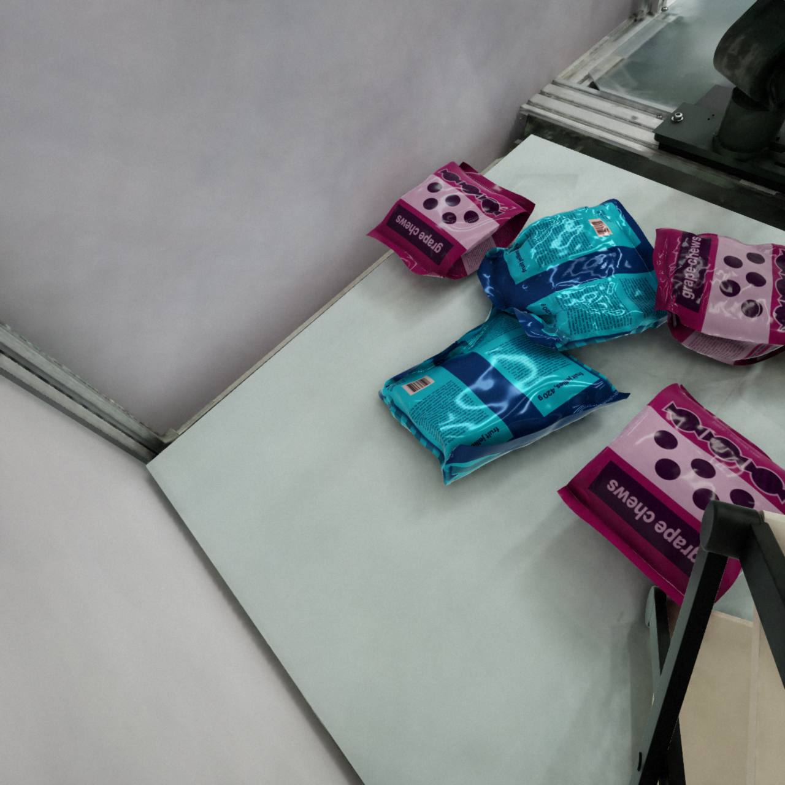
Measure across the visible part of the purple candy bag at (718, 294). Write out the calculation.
Actual size ≈ 13.3 cm
Endpoints: (718, 235), (718, 360)
Apparent size = 360 - 235 = 125 px
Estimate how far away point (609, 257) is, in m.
0.56
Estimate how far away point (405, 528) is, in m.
0.51
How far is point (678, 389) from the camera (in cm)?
46.2
